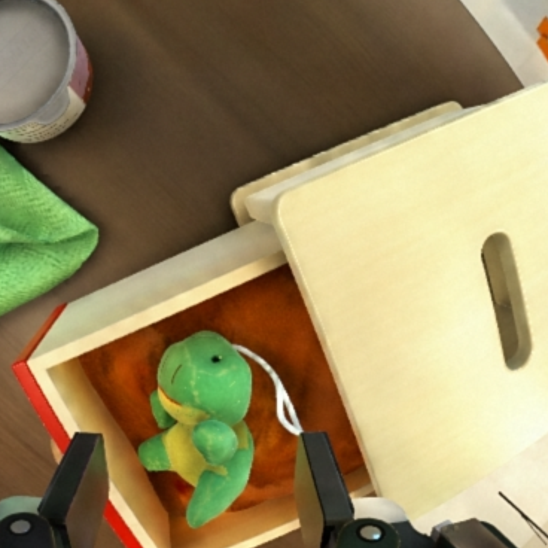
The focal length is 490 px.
- depth order the spot at pixel [252, 119] vs the wooden box seen at [420, 216] - farther: The spot at pixel [252, 119]
- the spot at pixel [128, 69] camera distance: 231 millimetres
- depth reading for the spot at pixel [90, 107]: 230 millimetres
- the spot at pixel [119, 520] range from camera: 170 millimetres
- closer to viewer the spot at pixel [253, 131] vs the spot at pixel [395, 192]: The spot at pixel [395, 192]
- camera range to the spot at pixel [338, 477]: 107 millimetres
- the spot at pixel [253, 131] distance from the wooden box seen at [420, 216]: 122 millimetres
